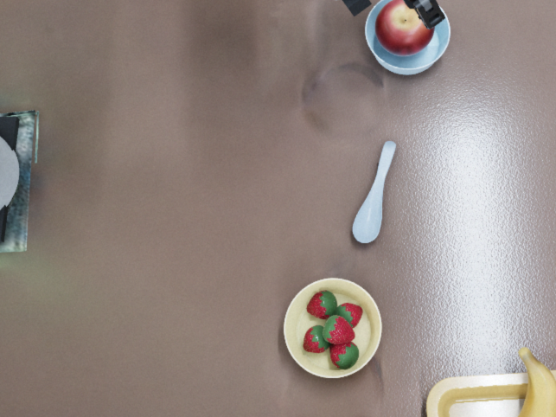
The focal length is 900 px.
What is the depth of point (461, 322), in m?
1.146
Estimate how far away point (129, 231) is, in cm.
118.8
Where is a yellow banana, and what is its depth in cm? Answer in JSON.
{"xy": [545, 407], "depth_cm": 105.0}
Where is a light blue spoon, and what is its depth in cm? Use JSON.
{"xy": [371, 219], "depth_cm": 119.1}
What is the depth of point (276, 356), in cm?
112.8
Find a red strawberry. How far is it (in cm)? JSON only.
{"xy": [322, 305], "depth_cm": 111.4}
